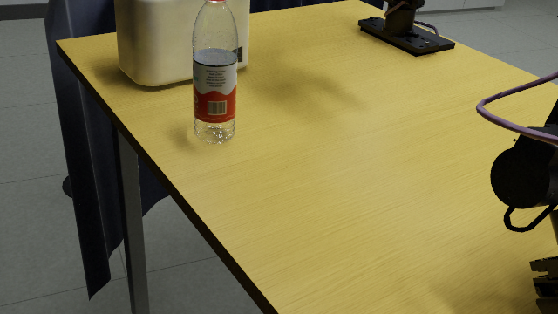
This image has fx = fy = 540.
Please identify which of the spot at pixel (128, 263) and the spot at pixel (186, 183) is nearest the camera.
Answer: The spot at pixel (186, 183)
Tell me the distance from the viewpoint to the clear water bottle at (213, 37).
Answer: Around 70.4cm
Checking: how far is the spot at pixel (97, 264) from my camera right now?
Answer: Around 149.6cm
